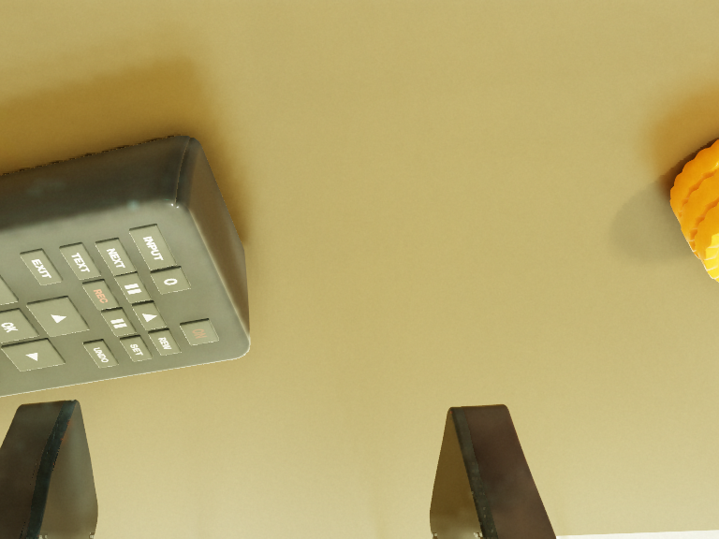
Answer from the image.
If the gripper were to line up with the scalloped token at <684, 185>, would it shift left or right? From what I can see, right.
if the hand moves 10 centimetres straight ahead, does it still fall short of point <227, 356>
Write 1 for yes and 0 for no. 0
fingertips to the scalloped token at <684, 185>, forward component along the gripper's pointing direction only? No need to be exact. 0.09 metres forward.
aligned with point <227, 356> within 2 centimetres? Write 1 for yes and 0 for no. 0
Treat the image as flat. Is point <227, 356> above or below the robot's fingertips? Point <227, 356> appears above the robot's fingertips in the image.
